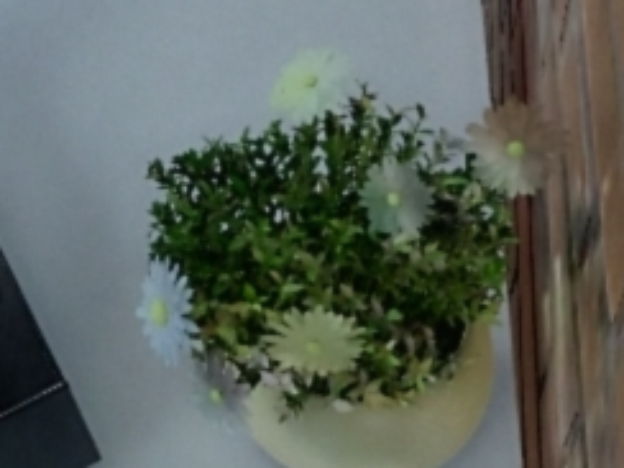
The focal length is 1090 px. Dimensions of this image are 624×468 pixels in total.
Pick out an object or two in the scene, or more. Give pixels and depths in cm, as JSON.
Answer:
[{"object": "artificial plant", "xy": [318, 364], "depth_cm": 42.0}]

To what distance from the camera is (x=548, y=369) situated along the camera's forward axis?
0.598 m

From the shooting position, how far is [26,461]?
48.9 cm

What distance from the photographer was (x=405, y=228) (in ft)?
1.415

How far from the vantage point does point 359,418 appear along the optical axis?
49.0cm

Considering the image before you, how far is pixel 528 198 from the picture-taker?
701 millimetres

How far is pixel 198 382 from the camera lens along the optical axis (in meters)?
0.442
